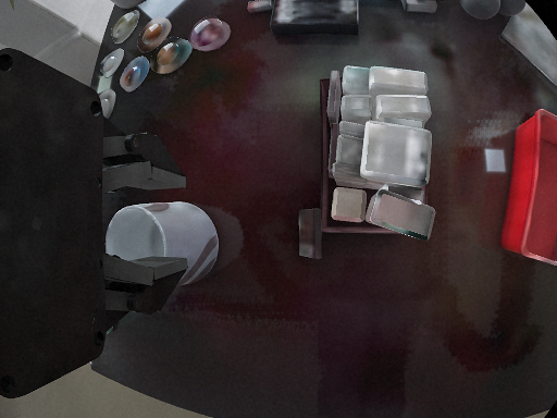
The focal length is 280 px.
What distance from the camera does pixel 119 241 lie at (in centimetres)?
26.7

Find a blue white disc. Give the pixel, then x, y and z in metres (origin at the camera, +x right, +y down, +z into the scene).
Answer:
(130, 78), at (-0.227, -0.199, 0.356)

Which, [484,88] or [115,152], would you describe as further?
[484,88]

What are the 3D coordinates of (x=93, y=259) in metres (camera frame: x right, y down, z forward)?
(-0.053, 0.014, 0.067)

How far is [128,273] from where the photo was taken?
0.10 meters

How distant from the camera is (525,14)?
212 millimetres

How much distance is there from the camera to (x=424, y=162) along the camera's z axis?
0.18m

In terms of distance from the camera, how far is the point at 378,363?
0.862ft

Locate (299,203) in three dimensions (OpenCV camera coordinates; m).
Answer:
(0.022, -0.006, 0.291)

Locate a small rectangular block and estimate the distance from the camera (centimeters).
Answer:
(312, 240), 24.8 centimeters

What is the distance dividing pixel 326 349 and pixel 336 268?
0.308 feet

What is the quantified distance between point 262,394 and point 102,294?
305mm

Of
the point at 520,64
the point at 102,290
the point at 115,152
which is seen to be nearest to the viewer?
the point at 102,290

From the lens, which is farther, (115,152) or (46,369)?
(115,152)

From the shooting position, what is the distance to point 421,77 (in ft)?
0.62

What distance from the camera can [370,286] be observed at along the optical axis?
0.884 ft

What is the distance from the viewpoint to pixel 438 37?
253 millimetres

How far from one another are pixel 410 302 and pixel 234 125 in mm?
275

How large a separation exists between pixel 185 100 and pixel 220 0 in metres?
0.17
